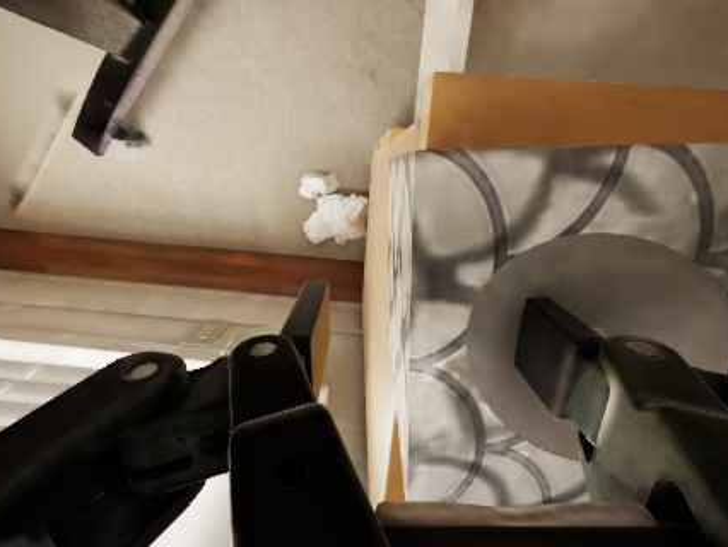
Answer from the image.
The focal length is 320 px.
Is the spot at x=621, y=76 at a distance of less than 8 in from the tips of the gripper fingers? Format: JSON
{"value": false}
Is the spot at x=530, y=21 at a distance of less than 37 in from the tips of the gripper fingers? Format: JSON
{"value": true}
